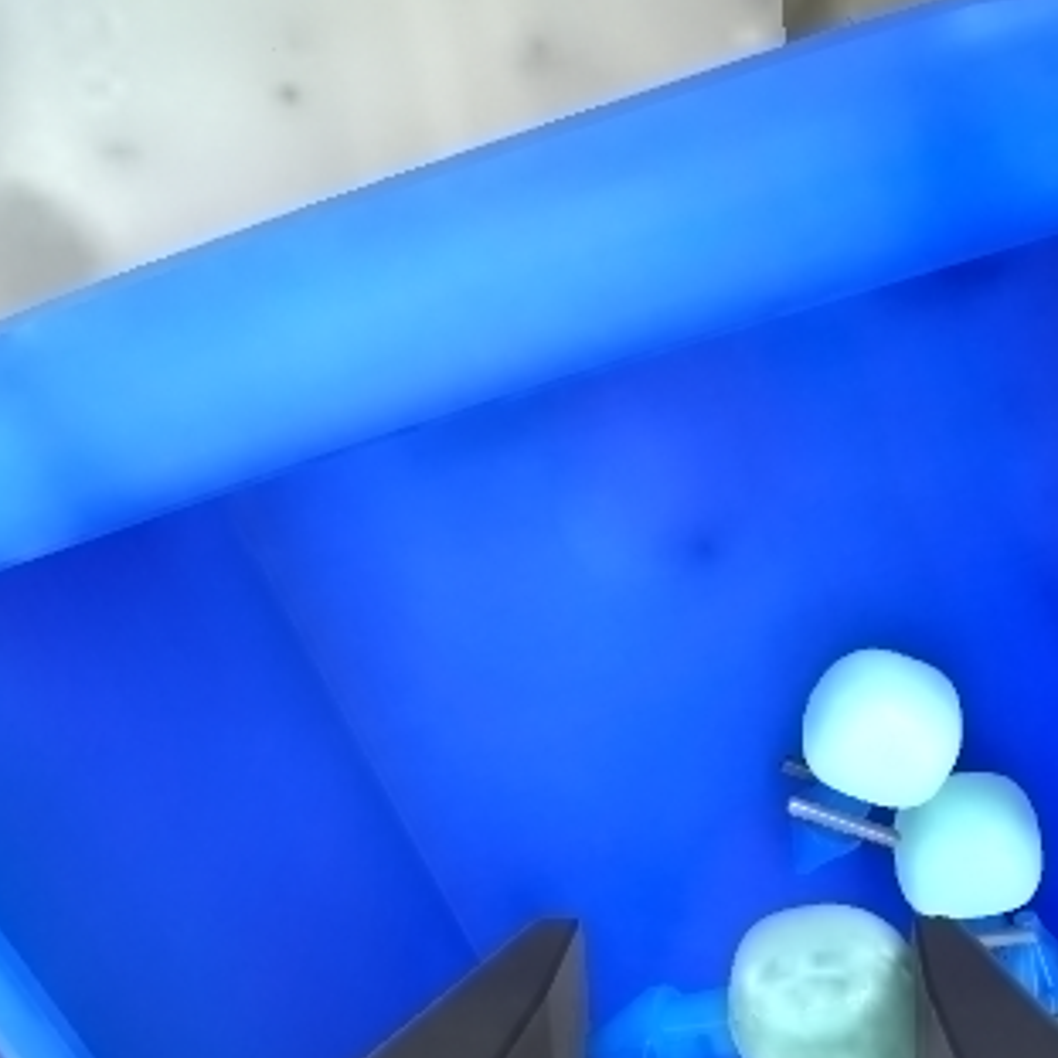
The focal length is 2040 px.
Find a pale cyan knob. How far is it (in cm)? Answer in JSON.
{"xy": [903, 712], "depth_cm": 16.4}
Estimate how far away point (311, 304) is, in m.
0.10
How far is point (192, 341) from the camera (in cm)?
10.0
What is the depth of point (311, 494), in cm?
16.3
